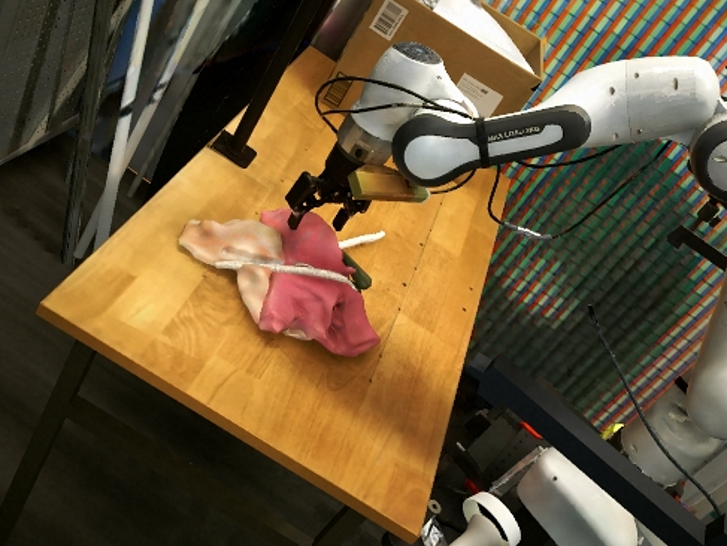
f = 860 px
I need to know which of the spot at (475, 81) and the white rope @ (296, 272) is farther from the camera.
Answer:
The spot at (475, 81).
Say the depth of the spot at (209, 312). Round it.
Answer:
1.3 meters.
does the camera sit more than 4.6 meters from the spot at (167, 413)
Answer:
No.
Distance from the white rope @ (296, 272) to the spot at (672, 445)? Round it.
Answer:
0.6 meters.
